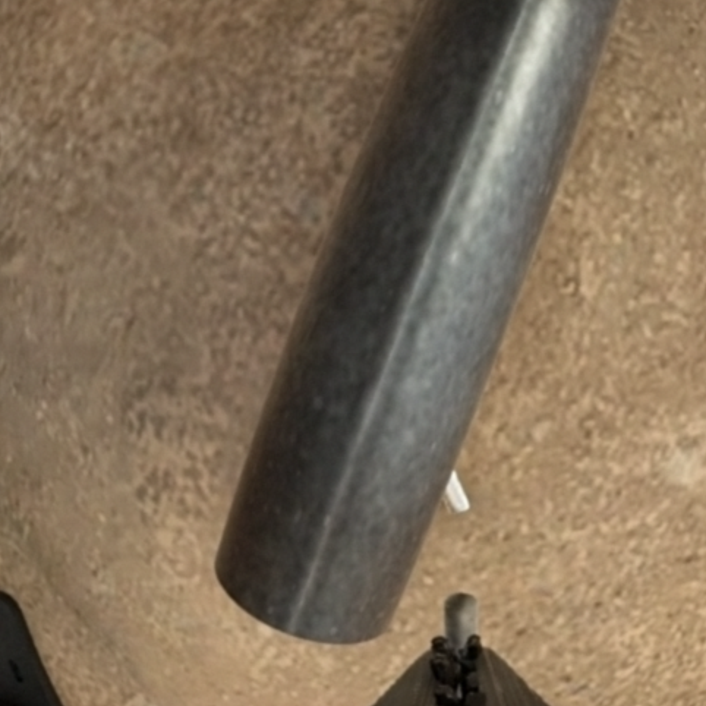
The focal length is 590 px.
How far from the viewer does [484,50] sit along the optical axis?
0.424 feet

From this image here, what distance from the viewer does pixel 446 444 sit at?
0.149 m

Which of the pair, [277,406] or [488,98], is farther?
[277,406]

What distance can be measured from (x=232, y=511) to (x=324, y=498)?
0.116 feet

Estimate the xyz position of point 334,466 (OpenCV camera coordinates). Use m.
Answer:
(-0.005, 0.027, 0.142)

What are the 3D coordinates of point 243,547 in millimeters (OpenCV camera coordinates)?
(-30, 52, 154)

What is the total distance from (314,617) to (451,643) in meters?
0.081

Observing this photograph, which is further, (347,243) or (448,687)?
(347,243)

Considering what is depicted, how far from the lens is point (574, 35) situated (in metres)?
0.130

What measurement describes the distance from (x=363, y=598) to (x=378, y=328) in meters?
0.072

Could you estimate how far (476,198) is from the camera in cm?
13.3

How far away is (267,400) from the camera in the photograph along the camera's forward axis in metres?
0.160

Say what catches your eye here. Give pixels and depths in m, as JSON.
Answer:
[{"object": "grey metal pipe", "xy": [525, 19], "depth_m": 0.127}]

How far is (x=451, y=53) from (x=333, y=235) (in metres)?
0.055

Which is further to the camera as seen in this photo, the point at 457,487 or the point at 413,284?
the point at 457,487

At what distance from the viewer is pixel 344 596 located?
147mm

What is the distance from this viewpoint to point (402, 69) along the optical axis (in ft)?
0.473

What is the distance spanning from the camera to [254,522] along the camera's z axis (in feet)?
0.499
